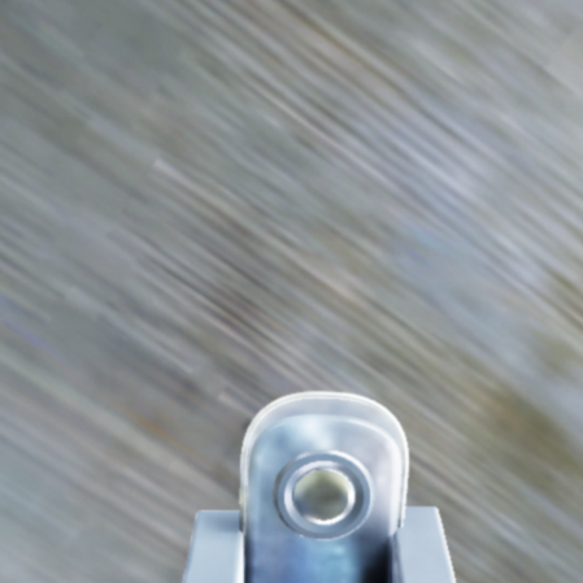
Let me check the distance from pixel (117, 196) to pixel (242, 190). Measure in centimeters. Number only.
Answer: 3.0
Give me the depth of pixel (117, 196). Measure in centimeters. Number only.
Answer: 26.0
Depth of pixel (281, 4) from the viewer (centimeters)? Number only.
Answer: 25.3
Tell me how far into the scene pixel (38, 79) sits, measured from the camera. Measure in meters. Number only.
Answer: 0.255
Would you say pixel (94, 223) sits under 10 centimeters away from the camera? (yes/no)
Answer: No.
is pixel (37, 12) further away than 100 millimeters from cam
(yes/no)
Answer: Yes.
